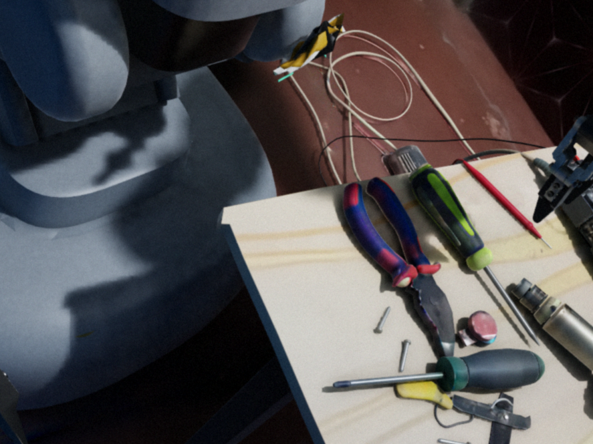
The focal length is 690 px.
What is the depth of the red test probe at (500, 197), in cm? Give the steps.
Real span: about 14.1 cm
Edge pixels: (463, 160), (551, 249)
Span in the image = sqrt((551 - 463)^2 + (249 - 160)^2) = 125 px
Depth = focal length * real span / span in the image = 690 * 14.1 / 125 = 77.8 cm
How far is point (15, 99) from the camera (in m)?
0.709
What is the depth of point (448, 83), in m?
1.711
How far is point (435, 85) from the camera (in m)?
1.683
